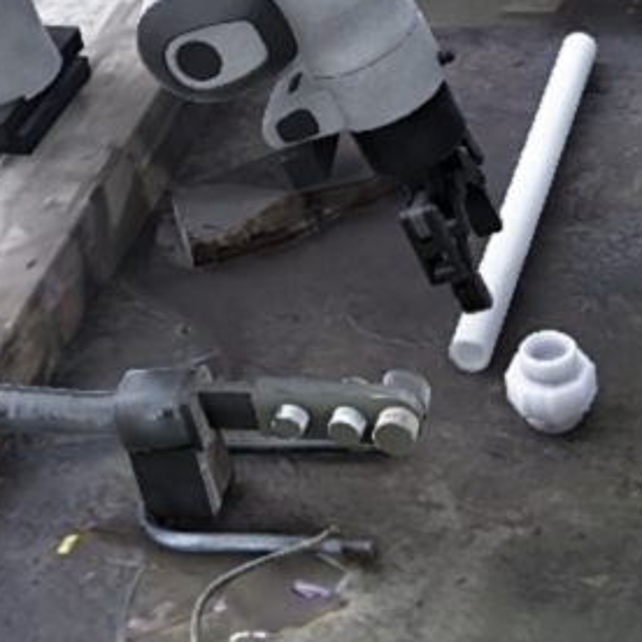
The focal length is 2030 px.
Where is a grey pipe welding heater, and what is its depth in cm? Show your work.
Location: (184, 412)
Endpoints: (195, 370), (195, 551)
Size in pixels = 551 - 370 = 181 px
Real size ≈ 13.1 cm
Depth = focal length * real size / size in pixels = 2030 * 13.1 / 181 = 146.9 cm
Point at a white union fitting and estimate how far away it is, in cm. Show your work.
Location: (536, 377)
Endpoints: (514, 358), (588, 405)
Size in pixels = sqrt((588 - 514)^2 + (405 - 358)^2) = 88 px
Real size ≈ 6.5 cm
Depth = focal length * real size / size in pixels = 2030 * 6.5 / 88 = 149.9 cm
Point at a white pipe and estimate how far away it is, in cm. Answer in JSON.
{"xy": [526, 205], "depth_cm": 171.8}
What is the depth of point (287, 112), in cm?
138.0
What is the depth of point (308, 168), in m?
1.387
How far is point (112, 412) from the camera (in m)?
1.458
